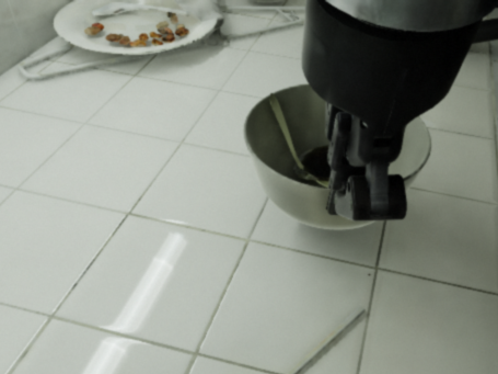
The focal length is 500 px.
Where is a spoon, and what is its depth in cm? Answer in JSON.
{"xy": [276, 106], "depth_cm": 41.2}
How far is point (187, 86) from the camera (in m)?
0.61
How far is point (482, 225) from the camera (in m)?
0.46
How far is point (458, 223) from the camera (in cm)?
45.9
